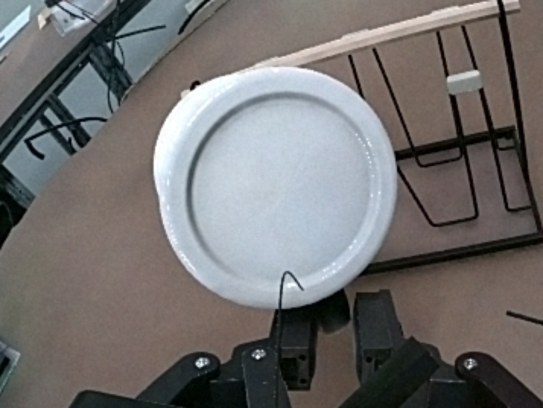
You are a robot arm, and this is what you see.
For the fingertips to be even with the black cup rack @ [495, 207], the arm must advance 7.7 inches.
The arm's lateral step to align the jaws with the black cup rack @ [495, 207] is 5.4 inches right.
